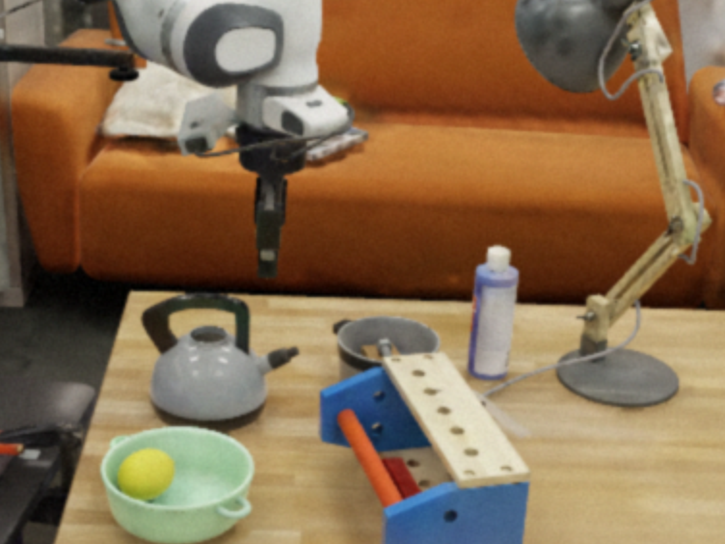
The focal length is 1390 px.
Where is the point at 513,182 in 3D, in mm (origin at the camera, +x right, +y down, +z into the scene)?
(369, -219, 3415)

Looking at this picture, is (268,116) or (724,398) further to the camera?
(724,398)

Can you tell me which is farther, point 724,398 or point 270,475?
point 724,398

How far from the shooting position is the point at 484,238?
133.72 inches

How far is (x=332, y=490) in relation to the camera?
1.473m

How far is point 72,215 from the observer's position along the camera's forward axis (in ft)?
11.346

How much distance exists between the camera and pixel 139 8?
4.726 feet

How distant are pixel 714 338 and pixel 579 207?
5.002 feet

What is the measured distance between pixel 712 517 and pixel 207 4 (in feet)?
2.437

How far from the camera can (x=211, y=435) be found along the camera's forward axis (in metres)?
1.462

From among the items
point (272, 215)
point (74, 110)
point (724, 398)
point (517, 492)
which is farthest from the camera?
point (74, 110)

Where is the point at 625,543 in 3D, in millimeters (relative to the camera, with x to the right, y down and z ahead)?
(266, 275, 1416)

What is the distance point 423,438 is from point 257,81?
1.414 feet

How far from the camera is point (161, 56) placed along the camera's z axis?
142.9 centimetres

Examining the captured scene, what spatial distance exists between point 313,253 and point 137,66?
1.706 meters

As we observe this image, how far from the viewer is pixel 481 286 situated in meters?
1.673

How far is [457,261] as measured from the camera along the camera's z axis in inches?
134.78
